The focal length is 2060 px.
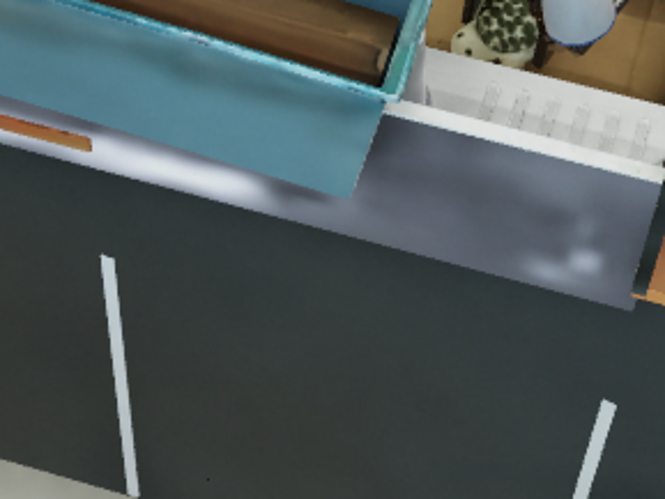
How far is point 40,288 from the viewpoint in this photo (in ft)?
4.624

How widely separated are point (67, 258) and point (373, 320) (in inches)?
8.32

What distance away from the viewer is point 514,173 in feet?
3.659

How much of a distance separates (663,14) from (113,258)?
1.307 ft

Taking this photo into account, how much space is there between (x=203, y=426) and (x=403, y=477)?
15.3 centimetres

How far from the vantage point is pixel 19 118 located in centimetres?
121.7

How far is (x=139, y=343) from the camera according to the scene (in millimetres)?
1434

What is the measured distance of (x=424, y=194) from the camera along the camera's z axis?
115.7 cm

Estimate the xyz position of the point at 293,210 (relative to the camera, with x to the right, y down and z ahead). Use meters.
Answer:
(-0.023, -0.023, 1.211)

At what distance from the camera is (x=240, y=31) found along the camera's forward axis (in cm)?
109.2

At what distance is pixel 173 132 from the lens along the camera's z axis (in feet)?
3.687

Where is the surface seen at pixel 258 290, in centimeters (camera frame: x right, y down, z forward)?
(-4.7, 2.7, 132.4)

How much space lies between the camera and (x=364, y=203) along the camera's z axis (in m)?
1.183
